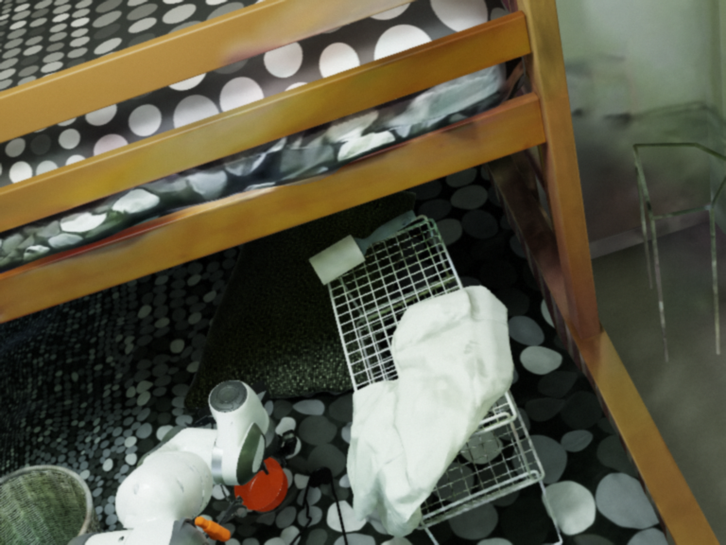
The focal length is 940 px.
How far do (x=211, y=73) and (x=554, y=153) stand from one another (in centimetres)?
57.9

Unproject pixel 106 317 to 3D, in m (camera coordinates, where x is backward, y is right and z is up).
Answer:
(-2.569, -0.701, -0.123)

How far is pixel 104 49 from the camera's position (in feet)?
5.58

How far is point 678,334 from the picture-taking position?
2982 millimetres

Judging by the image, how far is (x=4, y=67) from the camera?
1.74 m

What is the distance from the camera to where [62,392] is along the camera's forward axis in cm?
239.7

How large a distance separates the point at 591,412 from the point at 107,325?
4.312ft

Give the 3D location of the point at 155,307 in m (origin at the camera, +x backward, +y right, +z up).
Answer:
(-2.538, -0.560, -0.096)

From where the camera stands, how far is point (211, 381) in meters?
2.18

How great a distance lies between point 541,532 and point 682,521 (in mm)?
298

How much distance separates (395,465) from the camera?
153.2 cm

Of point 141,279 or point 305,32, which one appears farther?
point 141,279

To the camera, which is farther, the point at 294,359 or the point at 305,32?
the point at 294,359

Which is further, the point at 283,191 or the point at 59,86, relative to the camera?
the point at 283,191

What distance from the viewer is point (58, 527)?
1.97 m

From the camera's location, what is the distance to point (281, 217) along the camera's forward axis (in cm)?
158.0

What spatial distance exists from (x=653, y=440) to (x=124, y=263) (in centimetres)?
97.5
